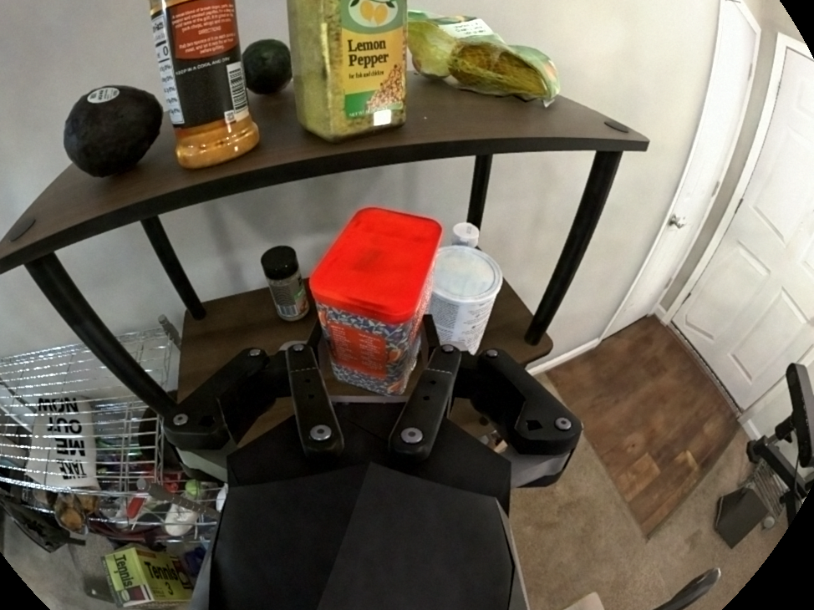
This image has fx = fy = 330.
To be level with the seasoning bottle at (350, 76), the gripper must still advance 9 millimetres.
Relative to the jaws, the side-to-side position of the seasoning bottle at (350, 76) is 13 millimetres to the left.
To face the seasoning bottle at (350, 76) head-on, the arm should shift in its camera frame up.
